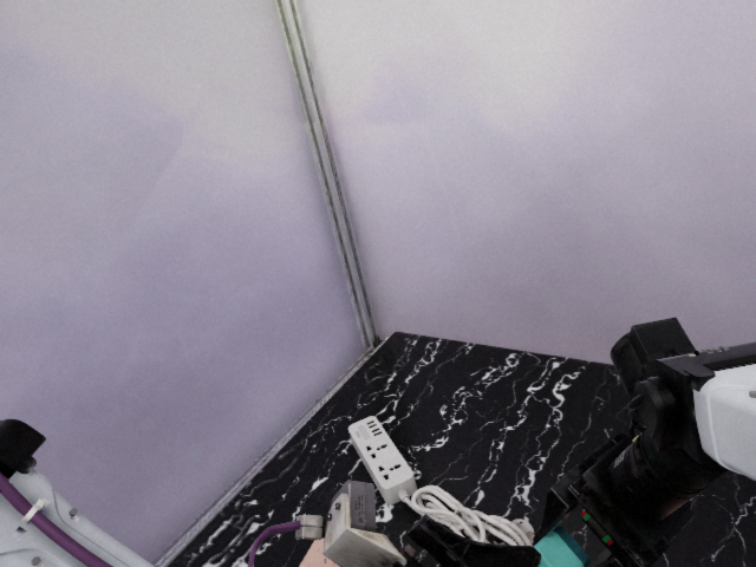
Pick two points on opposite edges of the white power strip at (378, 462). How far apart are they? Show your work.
Physical size ≈ 5.2 cm
Opposite edges: (367, 469), (398, 451)
Size in pixels = √((398 - 367)² + (469 - 451)²) = 36 px
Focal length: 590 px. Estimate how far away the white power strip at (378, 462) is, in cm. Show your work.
Distance = focal length × physical size / size in pixels = 590 × 5.2 / 36 = 85.2 cm
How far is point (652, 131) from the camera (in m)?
0.791
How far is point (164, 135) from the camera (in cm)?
82.5
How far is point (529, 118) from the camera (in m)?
0.870
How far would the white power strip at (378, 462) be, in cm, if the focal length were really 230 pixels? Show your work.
Distance = focal length × physical size / size in pixels = 230 × 5.2 / 36 = 33.2 cm
